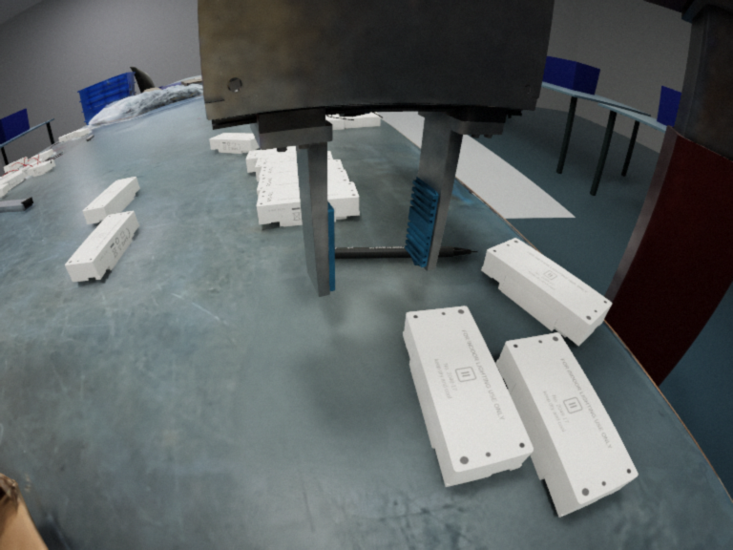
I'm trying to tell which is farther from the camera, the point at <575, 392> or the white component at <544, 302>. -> As for the point at <575, 392> and the white component at <544, 302>, the farther away is the white component at <544, 302>.
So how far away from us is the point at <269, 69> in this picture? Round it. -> Along the camera's viewing axis, the point at <269, 69> is 9 centimeters out.
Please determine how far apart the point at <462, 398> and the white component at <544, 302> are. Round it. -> The distance from the point at <462, 398> to the white component at <544, 302> is 10 centimeters.
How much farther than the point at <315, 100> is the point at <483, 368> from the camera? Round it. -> Relative to the point at <315, 100>, the point at <483, 368> is further back by 6 centimeters.
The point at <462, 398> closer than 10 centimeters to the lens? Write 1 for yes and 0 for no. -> 0
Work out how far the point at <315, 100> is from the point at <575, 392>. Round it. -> A string stretched from the point at <315, 100> to the point at <575, 392> would measure 17 centimeters.
